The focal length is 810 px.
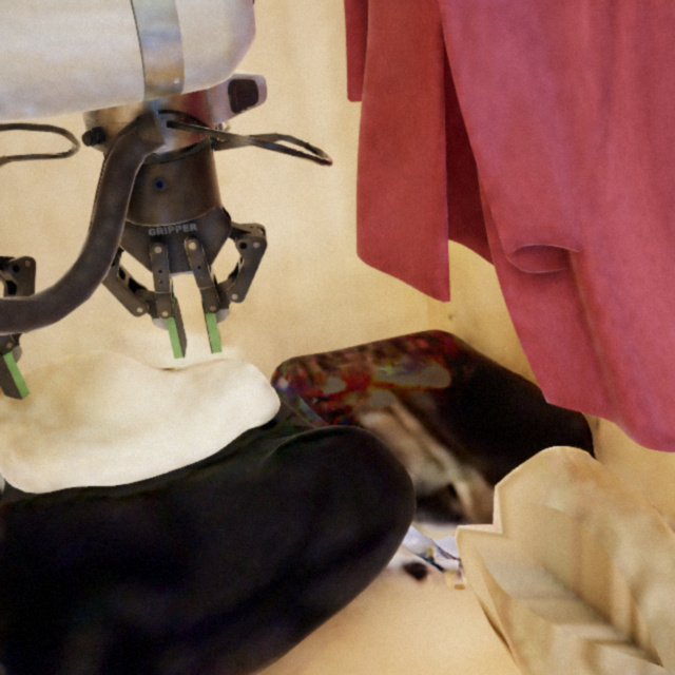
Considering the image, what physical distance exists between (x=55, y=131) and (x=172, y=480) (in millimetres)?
264

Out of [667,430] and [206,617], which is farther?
[206,617]

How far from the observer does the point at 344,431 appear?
0.60m

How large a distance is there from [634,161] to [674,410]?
0.13m

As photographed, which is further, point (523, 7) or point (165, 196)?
point (165, 196)

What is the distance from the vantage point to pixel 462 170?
665 mm

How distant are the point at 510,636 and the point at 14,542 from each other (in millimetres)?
348

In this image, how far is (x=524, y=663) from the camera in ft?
1.63

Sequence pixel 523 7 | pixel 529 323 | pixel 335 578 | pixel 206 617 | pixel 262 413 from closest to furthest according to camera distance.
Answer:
pixel 523 7 < pixel 529 323 < pixel 206 617 < pixel 335 578 < pixel 262 413

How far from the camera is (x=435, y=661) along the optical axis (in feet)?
2.01

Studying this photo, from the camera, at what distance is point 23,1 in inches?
14.70

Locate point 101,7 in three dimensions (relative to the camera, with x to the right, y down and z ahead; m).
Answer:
(-0.113, -0.157, 0.386)

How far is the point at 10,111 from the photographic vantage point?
0.41 metres

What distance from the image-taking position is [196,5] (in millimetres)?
402

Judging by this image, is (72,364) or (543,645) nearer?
(543,645)

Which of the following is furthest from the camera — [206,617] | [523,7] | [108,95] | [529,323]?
[206,617]

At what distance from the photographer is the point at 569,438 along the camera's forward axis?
2.267ft

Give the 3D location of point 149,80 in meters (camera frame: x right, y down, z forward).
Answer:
(-0.098, -0.133, 0.419)

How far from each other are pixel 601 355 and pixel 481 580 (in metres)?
0.21

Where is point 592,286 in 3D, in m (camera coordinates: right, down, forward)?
(0.129, -0.026, 0.409)

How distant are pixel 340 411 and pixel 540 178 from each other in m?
0.38

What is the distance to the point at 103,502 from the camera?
0.59 m

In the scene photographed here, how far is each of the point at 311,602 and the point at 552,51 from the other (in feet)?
1.36
